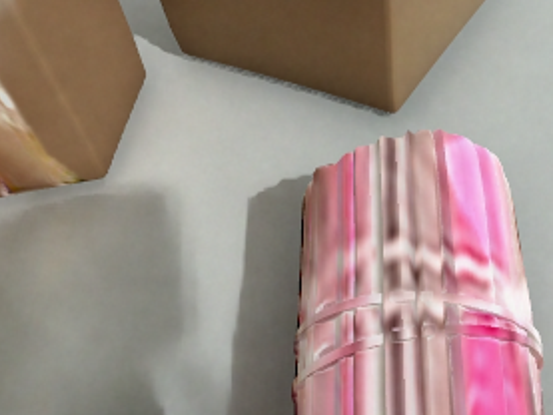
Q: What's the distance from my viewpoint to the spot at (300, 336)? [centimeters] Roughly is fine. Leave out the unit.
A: 10
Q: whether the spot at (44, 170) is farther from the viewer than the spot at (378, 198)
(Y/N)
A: Y.
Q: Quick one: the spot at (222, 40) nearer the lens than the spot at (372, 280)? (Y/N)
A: N.
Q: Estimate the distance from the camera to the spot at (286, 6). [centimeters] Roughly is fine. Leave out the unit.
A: 15
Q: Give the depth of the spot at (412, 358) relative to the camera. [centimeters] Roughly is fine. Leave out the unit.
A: 8
